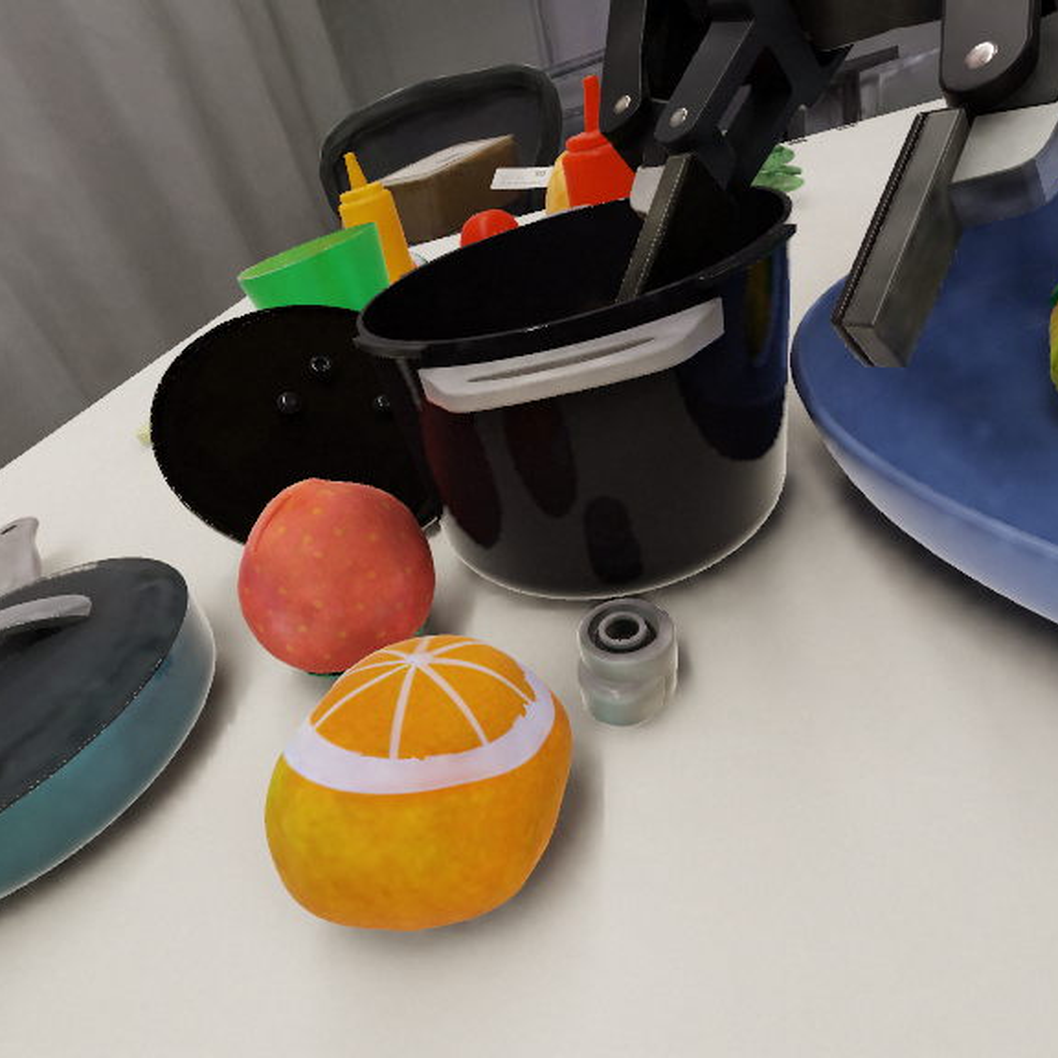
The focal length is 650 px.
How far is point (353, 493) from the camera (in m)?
0.170
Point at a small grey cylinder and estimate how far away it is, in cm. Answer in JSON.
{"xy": [630, 632], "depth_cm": 15.4}
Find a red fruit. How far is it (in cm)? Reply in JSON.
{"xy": [324, 590], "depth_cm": 15.8}
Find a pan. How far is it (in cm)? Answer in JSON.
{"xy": [168, 700], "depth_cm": 17.0}
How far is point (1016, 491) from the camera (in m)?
0.159
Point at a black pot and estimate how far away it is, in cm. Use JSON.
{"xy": [500, 397], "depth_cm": 12.2}
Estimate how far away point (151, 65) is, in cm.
114.7
